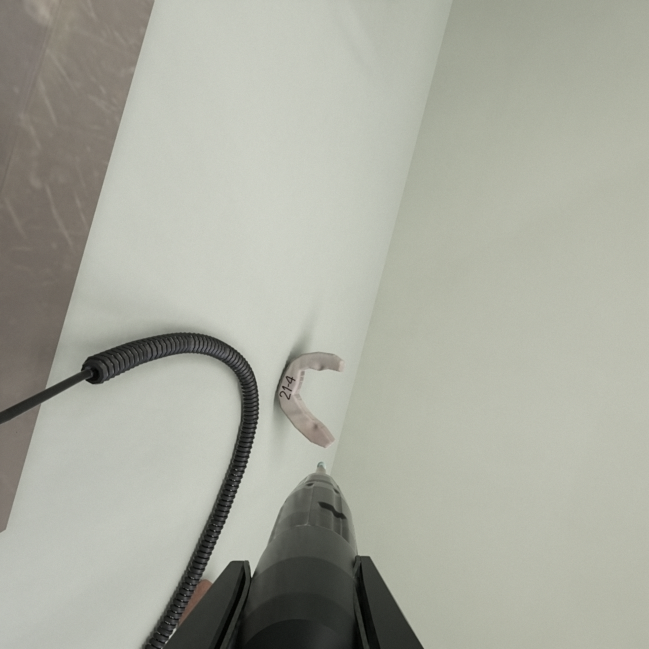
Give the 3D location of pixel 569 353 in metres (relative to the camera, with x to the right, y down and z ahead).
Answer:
(0.201, 0.024, 0.360)

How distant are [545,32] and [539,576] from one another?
458 mm

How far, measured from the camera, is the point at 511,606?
1.241 ft

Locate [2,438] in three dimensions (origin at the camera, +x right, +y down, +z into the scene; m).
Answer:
(-0.116, 0.041, 0.158)

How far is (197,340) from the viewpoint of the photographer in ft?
0.704

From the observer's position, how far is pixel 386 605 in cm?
8.0

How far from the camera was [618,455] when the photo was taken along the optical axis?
1.128ft

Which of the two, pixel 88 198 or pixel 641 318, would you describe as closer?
pixel 88 198

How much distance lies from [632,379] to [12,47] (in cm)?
41.1

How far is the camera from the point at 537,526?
370mm

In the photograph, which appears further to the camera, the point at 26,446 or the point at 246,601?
the point at 26,446

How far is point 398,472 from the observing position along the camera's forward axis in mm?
426

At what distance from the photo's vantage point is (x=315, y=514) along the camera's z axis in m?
0.122

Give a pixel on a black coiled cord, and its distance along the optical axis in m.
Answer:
[134, 357], 0.169 m

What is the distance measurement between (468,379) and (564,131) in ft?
0.732

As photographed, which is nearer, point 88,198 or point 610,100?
point 88,198

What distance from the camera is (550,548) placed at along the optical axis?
365 millimetres

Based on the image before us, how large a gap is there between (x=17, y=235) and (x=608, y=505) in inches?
16.52
